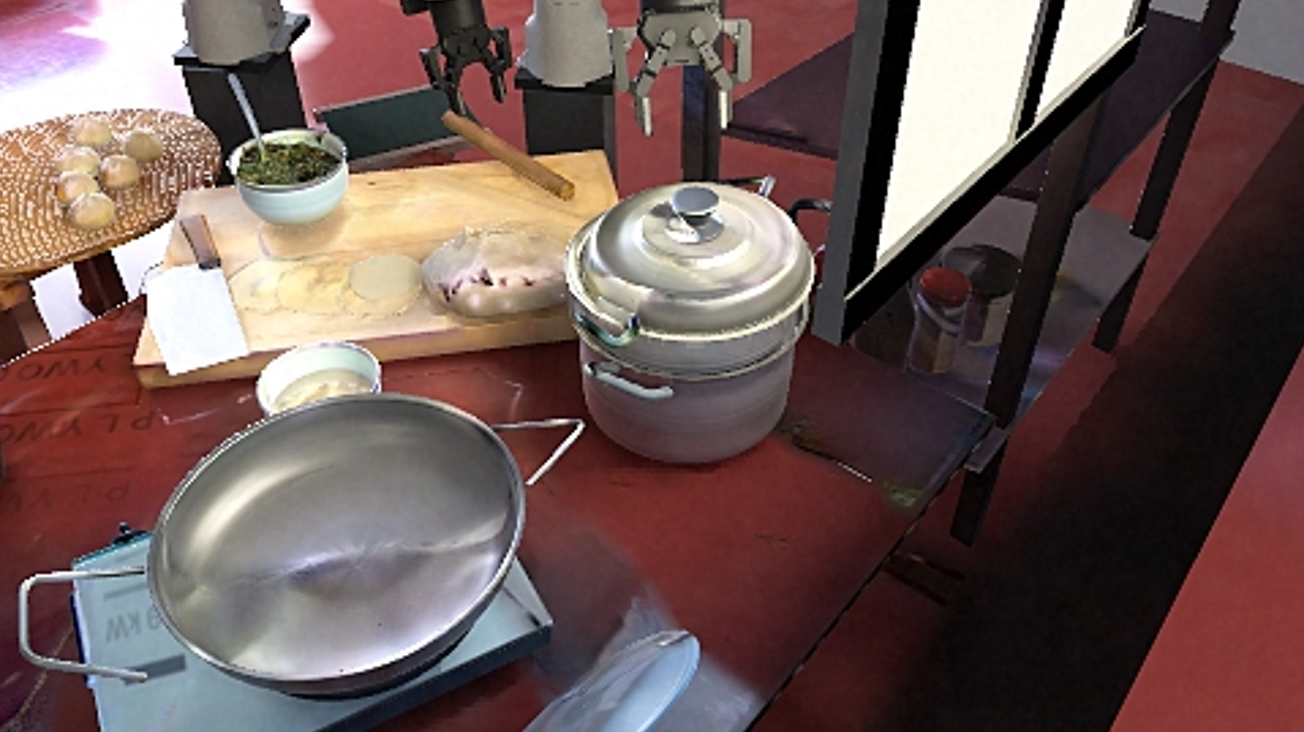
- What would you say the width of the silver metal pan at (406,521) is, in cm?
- Width-wise, the silver metal pan at (406,521) comes in at 30.7 cm.
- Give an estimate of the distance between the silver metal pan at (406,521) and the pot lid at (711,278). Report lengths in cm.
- The distance separating the silver metal pan at (406,521) and the pot lid at (711,278) is roughly 36.6 cm.
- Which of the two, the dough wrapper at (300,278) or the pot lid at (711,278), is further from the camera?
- Measured from the camera, the farther of the dough wrapper at (300,278) and the pot lid at (711,278) is the dough wrapper.
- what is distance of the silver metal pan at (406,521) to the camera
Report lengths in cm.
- As far as I can tell, the silver metal pan at (406,521) is 97.5 cm from the camera.
